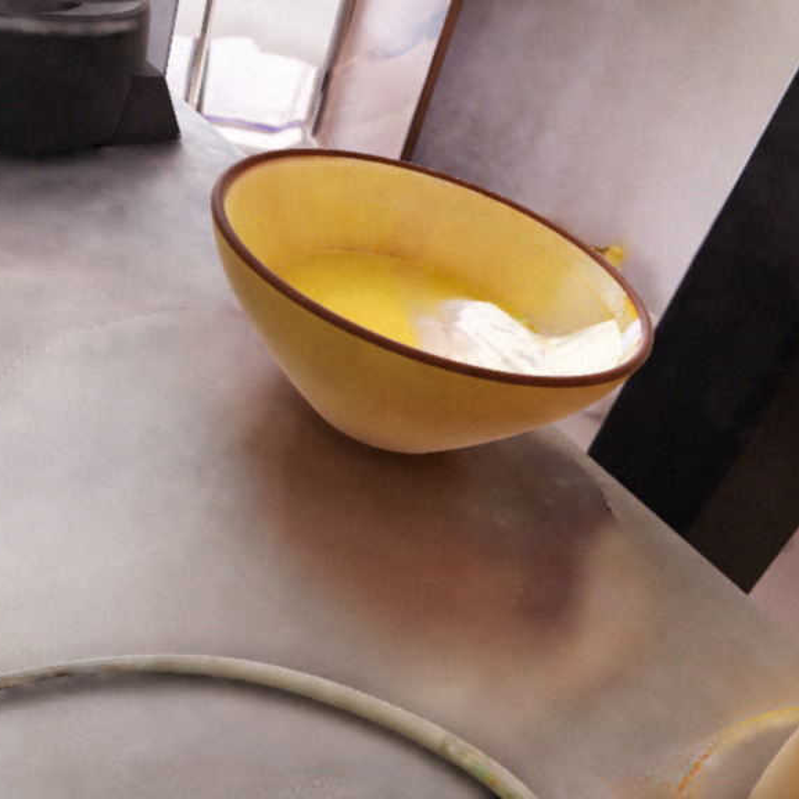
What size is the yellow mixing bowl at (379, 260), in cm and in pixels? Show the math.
Physical span ≈ 15.3 cm
Edges: (213, 231), (612, 390)
Span in pixels = sqrt((612 - 213)^2 + (390 - 231)^2) = 430 px
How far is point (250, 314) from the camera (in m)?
0.322
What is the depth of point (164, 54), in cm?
132.5
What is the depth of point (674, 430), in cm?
69.7
